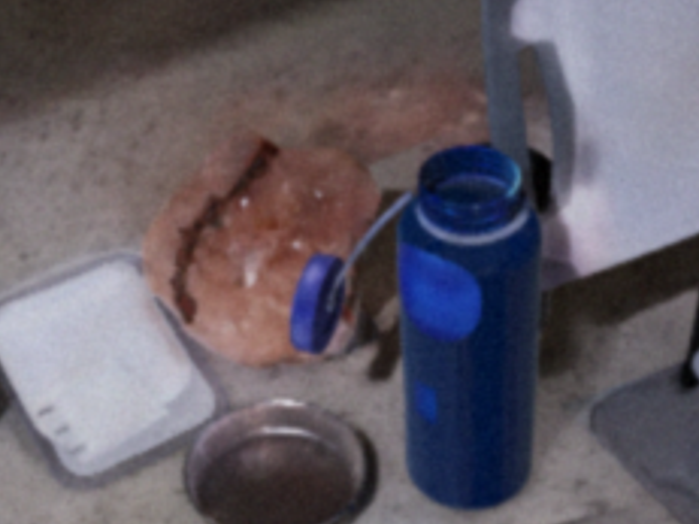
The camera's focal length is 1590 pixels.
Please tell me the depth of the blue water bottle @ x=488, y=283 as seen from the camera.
97.9 centimetres, roughly.
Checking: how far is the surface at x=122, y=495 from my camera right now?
I'd say 116.1 centimetres.
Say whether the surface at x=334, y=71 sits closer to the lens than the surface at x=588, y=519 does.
no
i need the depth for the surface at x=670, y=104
The camera is 107.8 centimetres from the surface at x=670, y=104.
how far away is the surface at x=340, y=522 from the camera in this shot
112.1 centimetres from the camera.
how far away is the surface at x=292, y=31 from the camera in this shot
It's 130.0 centimetres away.
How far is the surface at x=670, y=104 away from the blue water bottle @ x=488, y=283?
~19.9 centimetres
